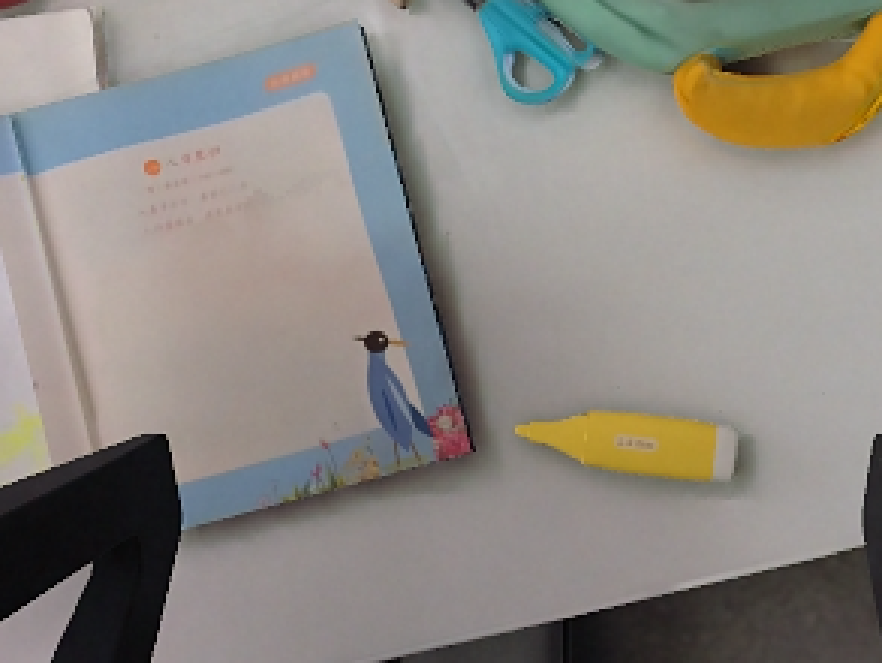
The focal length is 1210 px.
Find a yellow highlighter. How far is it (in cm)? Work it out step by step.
Pixel: (675, 441)
Endpoints: (515, 430), (736, 454)
Size in pixels = sqrt((736 - 515)^2 + (454 - 430)^2) = 222 px
Physical size: about 10.1 cm
Distance from the camera = focal length * physical size / size in pixels = 1210 * 10.1 / 222 = 55.0 cm
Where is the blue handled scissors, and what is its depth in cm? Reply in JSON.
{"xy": [513, 34], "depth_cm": 57.1}
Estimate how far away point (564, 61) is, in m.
0.57
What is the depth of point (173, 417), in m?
0.56
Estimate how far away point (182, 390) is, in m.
0.56
